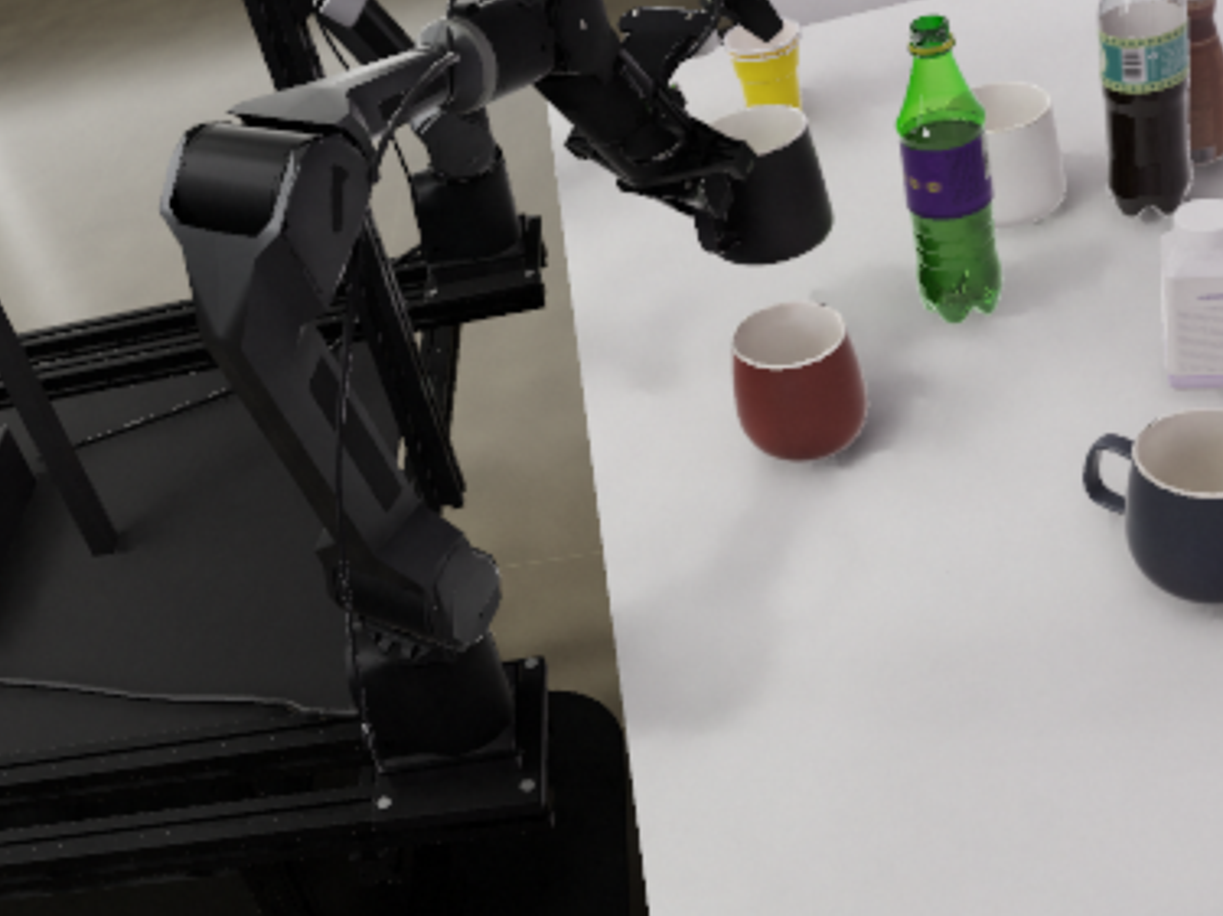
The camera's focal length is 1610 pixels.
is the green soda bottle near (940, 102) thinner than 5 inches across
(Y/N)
Y
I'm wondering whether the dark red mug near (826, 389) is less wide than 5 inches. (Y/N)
Y
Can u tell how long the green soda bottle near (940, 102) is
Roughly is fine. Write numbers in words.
nine inches
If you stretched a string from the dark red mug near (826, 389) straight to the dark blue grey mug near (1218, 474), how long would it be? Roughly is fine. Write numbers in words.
ten inches
